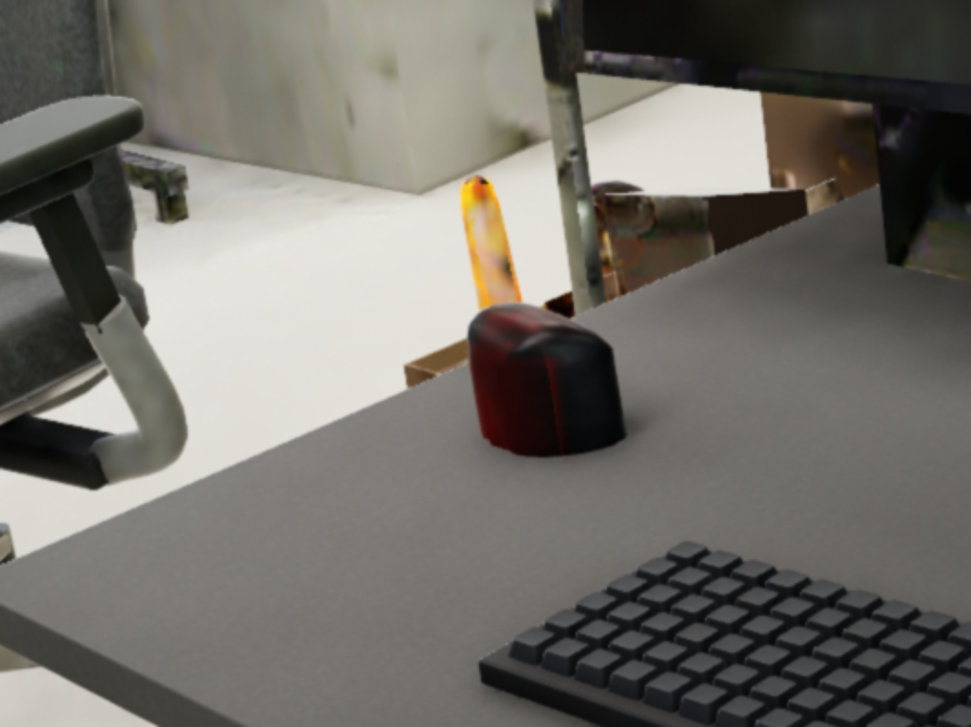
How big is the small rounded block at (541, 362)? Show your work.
Real span ≈ 7.7 cm
Endpoints: (532, 304), (558, 457)
Apparent span = √((558 - 532)² + (457 - 304)²) = 155 px
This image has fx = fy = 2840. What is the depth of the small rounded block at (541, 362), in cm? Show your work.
Depth = focal length · real span / apparent span = 2840 · 7.7 / 155 = 141.1 cm
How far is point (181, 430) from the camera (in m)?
2.255
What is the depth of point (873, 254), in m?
1.610
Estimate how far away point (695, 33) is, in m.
1.431
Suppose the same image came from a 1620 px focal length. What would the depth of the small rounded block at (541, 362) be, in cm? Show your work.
Depth = focal length · real span / apparent span = 1620 · 7.7 / 155 = 80.5 cm
